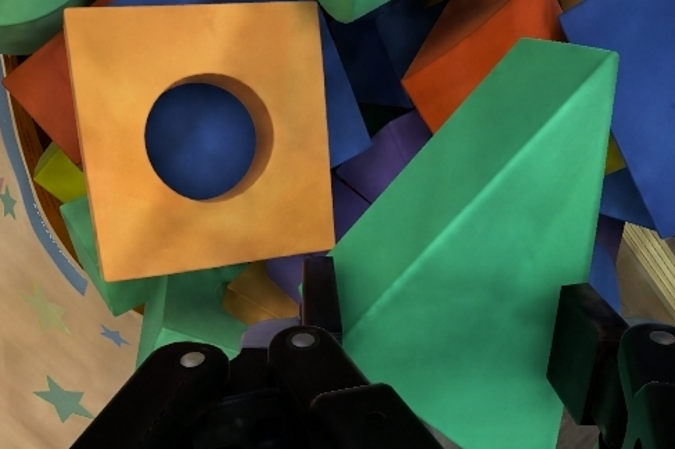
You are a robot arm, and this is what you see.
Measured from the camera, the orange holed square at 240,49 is 207 millimeters away.
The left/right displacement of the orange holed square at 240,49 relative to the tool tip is 47 millimeters left.
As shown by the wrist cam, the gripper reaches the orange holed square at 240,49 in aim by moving up.
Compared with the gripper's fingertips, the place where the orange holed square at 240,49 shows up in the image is higher.
